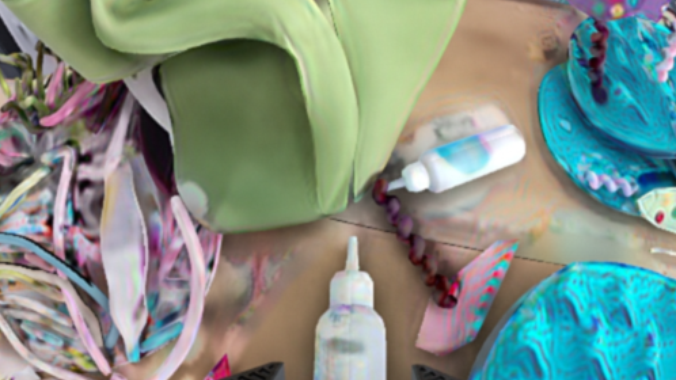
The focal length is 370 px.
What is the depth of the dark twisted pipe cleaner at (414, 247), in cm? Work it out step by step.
Actual size: about 7.3 cm
Opposite edges: (376, 182), (451, 308)
Size in the image = sqrt((451 - 376)^2 + (308 - 182)^2) = 147 px
Depth = focal length * actual size / size in the image = 370 * 7.3 / 147 = 18.4 cm
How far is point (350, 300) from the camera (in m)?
0.15
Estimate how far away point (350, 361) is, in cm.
13.3
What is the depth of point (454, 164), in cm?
19.3
